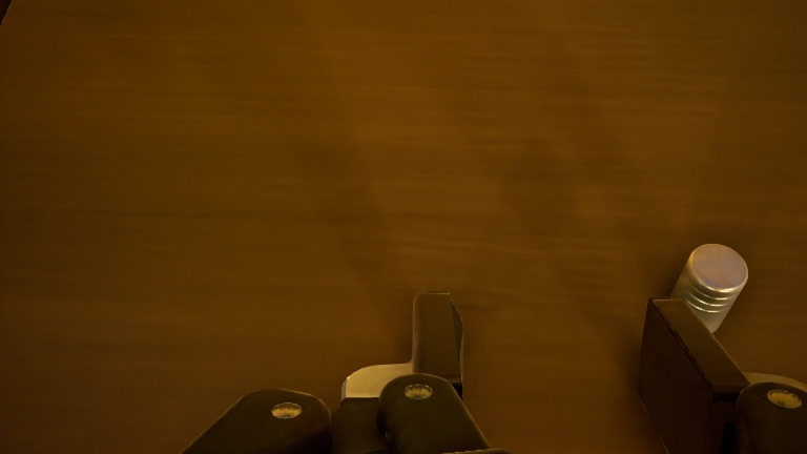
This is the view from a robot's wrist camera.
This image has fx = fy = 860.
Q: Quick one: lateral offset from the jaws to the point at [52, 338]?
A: Something like 10.1cm to the left.
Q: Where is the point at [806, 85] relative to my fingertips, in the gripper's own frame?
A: Go 7.8cm to the right, 3.9cm up and 7.1cm forward.
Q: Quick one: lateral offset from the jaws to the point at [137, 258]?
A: Something like 8.7cm to the left.
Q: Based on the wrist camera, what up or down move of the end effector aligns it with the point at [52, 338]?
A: Should be 0.3cm down.
